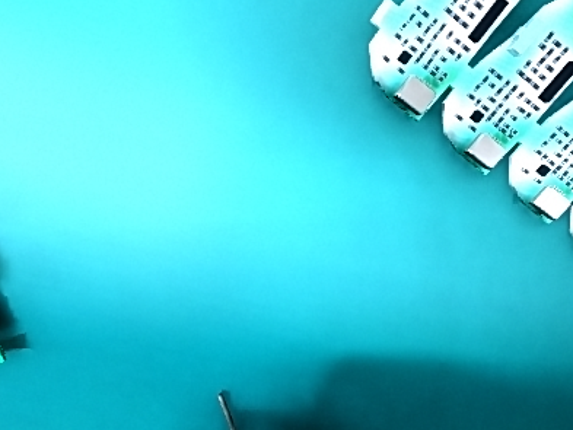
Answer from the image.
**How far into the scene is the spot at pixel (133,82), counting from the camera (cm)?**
I'd say 6.2 cm.

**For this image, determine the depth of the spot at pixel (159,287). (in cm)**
It's 7.7 cm away.

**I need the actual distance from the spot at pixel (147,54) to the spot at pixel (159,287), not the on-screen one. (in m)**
~0.056 m

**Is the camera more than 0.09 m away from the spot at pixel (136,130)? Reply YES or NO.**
NO

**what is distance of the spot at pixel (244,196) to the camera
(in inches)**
Maybe 2.8 in.

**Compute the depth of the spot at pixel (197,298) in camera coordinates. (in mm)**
Around 79 mm.

